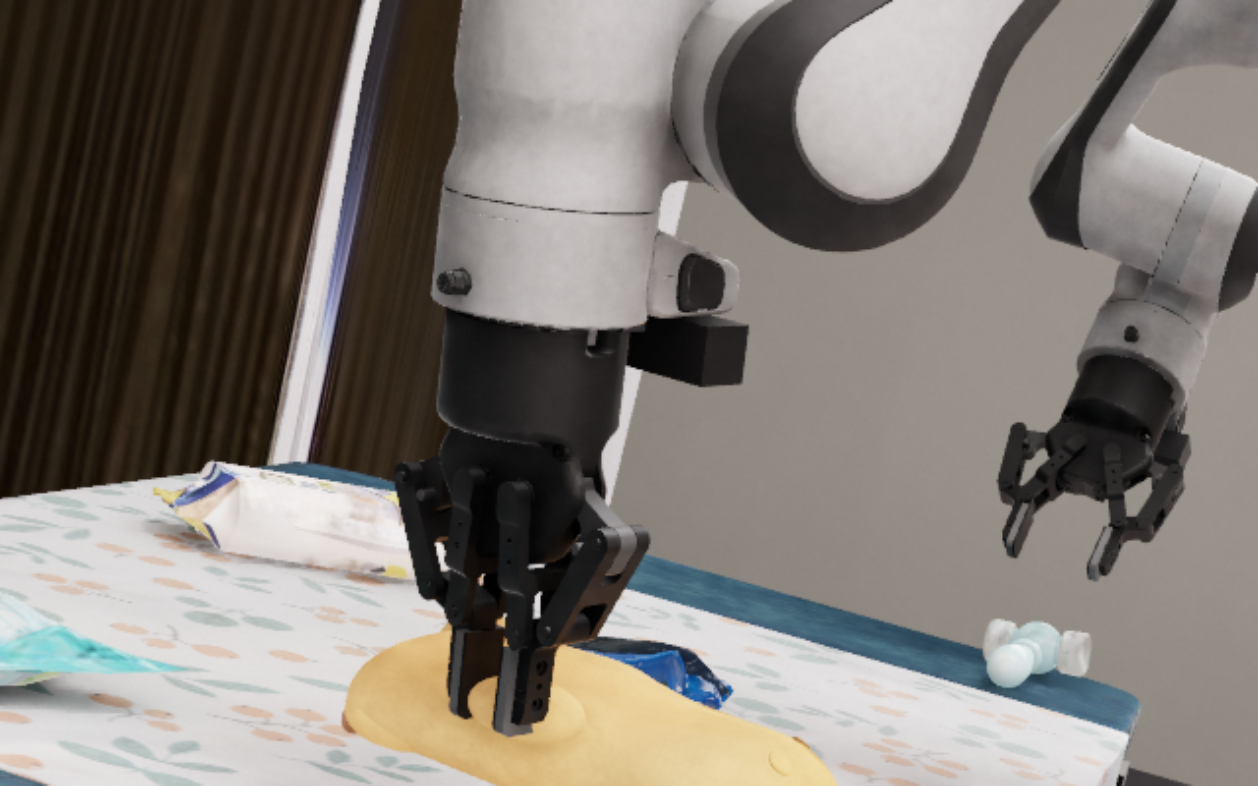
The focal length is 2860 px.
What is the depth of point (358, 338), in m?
2.618
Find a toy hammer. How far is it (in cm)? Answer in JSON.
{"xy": [1005, 665], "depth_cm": 203.5}
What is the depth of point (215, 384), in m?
2.458
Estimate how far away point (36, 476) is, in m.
2.299
